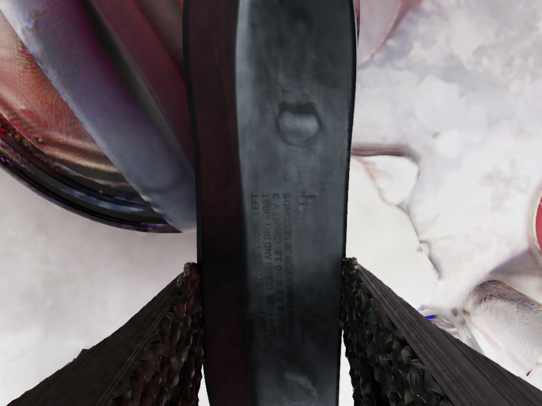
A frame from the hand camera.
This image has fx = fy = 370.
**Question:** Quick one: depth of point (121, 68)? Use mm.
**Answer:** about 119 millimeters

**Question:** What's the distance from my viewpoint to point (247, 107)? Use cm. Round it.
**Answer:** about 9 centimeters

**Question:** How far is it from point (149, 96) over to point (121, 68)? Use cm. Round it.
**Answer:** about 1 centimeter

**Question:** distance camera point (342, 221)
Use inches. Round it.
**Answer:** about 4 inches

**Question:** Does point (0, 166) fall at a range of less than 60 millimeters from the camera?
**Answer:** no

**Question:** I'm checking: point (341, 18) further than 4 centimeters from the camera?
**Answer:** yes

